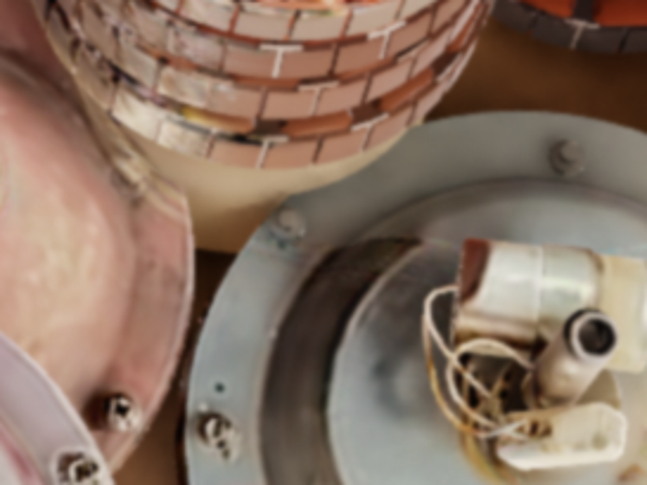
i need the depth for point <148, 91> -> Around 90.2 cm.
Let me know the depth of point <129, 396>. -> Around 93.5 cm.
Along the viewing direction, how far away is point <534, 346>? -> Around 90.5 cm.
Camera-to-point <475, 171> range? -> Around 97.1 cm.
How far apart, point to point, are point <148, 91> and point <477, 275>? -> Around 9.6 cm.
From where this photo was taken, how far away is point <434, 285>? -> Around 94.1 cm.
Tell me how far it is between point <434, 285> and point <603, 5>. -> Around 12.1 cm.
